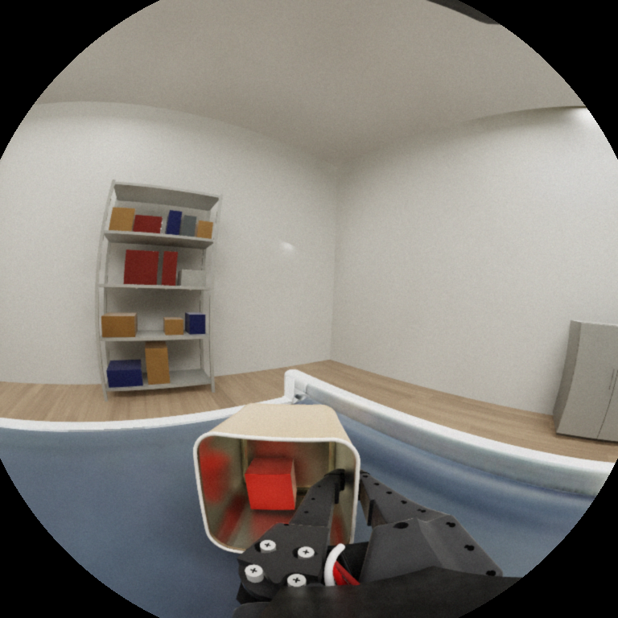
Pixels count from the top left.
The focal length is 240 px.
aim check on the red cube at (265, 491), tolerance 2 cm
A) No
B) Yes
A

